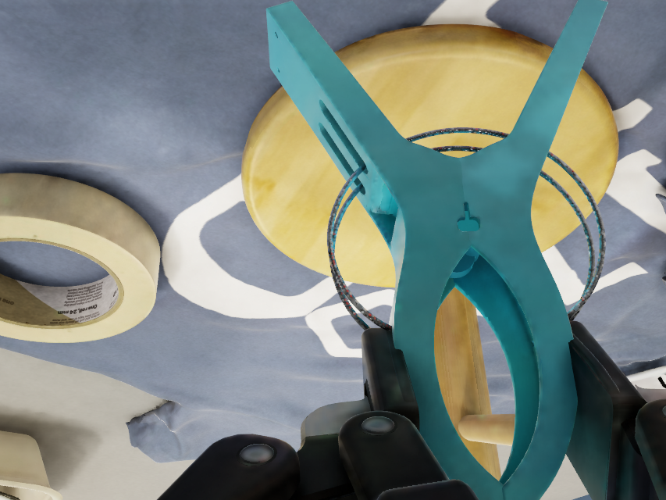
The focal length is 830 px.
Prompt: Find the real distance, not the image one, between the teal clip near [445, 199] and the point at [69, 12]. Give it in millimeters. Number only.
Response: 186

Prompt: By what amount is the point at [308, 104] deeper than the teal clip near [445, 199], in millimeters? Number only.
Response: 26

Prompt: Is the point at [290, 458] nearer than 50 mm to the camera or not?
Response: No.

